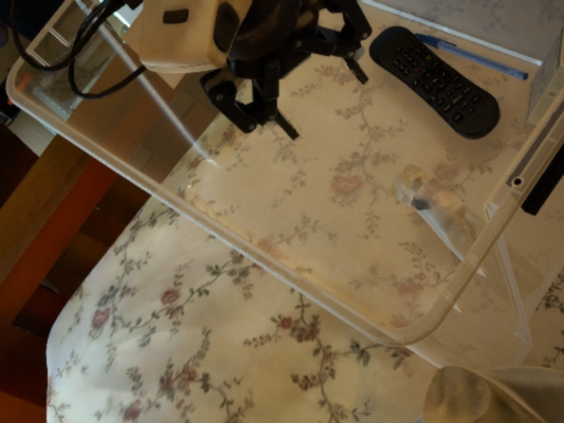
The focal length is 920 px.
- What's the range from the camera to the black remote control at 415,65? I need it in meters. Tell me briefly.
- About 1.005 metres.
- Estimate depth: point 400,371. I need it in meters. Tell me briefly.
- 0.884 metres or so.
- depth check: the blue pen at 499,66 vs point 80,29, which is farther
Tell me briefly.
- The blue pen at 499,66.
- what is distance of the translucent cylinder at 455,225 to the camera
I need it in meters. Tell me briefly.
- Around 0.890 metres.
- What is the true 3D distance from the black remote control at 415,65 to the blue pen at 499,66? I need it in meters. Tell me briefly.
- approx 0.091 metres
- Measure how far the translucent cylinder at 455,225 and point 415,55 are from each other. I need it in meters. Tell me briefly.
- Best guess: 0.224 metres.
- Can you tell how far point 194,325 is from the camera? I need it in meters. Tell me briefly.
- Estimated at 1.020 metres.
- depth of point 415,55
I need it in meters. Tell me briefly.
- It's 1.013 metres away.
